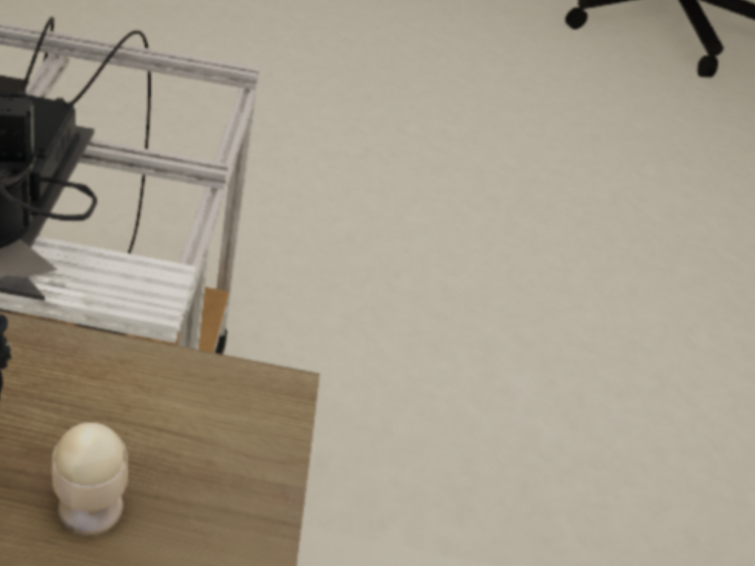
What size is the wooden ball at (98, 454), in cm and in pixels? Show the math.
Physical size ≈ 4.1 cm
Opposite edges: (55, 454), (123, 454)
Size in pixels = 123 - 55 = 68 px
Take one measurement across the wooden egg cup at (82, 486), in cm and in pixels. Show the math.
Physical size ≈ 4.6 cm
Opposite edges: (52, 486), (126, 486)
Size in pixels = 126 - 52 = 74 px
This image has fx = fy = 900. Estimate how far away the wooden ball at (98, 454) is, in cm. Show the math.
Depth = focal length × physical size / size in pixels = 900 × 4.1 / 68 = 54.3 cm
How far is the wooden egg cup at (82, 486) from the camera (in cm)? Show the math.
Depth = focal length × physical size / size in pixels = 900 × 4.6 / 74 = 55.9 cm
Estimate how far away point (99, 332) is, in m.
0.729
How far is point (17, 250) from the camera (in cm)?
80.0
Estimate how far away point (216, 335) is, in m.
1.249
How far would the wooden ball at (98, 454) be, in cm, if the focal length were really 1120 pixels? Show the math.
Depth = focal length × physical size / size in pixels = 1120 × 4.1 / 68 = 67.5 cm
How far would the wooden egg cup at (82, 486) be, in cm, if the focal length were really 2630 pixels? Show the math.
Depth = focal length × physical size / size in pixels = 2630 × 4.6 / 74 = 163.5 cm
